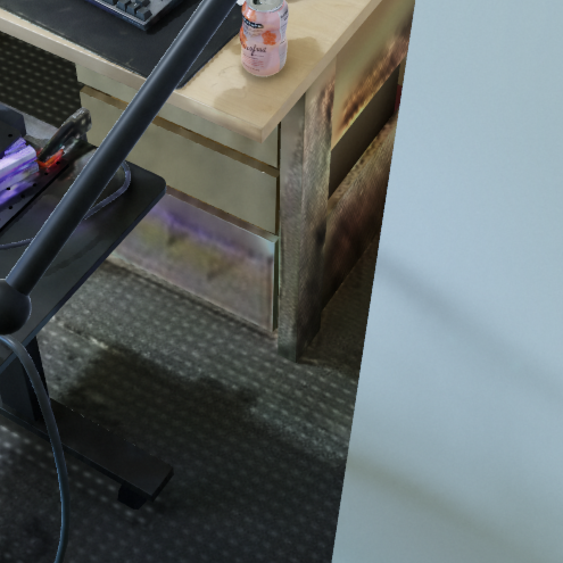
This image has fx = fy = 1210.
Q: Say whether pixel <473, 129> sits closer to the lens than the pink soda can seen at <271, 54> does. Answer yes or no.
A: Yes
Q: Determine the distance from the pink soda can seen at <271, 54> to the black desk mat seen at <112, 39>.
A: 0.8 ft
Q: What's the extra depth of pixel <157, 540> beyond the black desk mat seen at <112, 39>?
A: 1.1 ft
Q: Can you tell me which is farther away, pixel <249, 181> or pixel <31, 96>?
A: Pixel <31, 96>
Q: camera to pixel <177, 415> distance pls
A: 7.6 ft
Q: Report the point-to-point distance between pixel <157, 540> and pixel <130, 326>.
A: 1.6 ft
